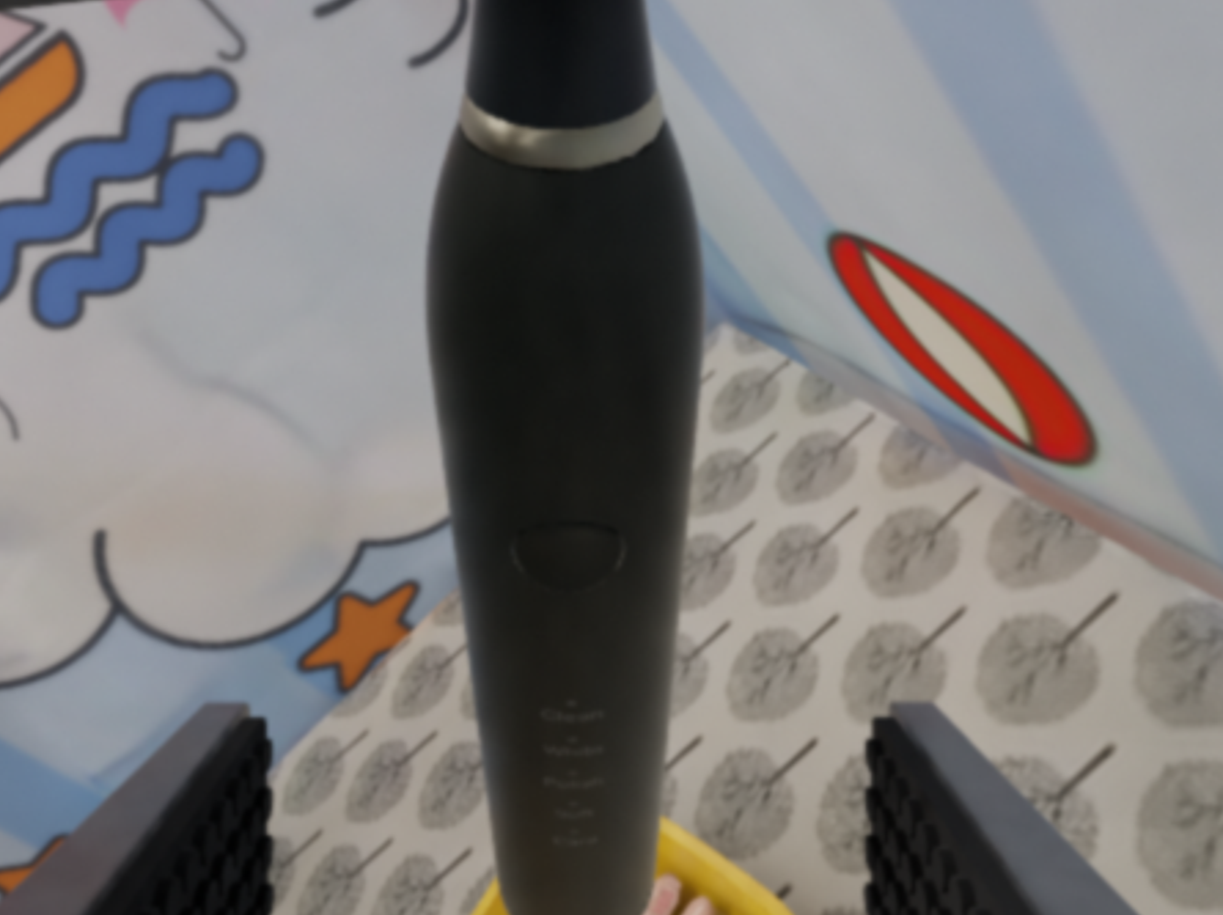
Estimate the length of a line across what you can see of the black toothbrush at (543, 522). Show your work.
Actual size ≈ 2.2 cm
Endpoints: (450, 522), (686, 522)
Size in pixels = 686 - 450 = 236 px
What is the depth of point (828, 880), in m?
0.43
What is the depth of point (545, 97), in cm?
7.0
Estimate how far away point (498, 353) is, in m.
0.08
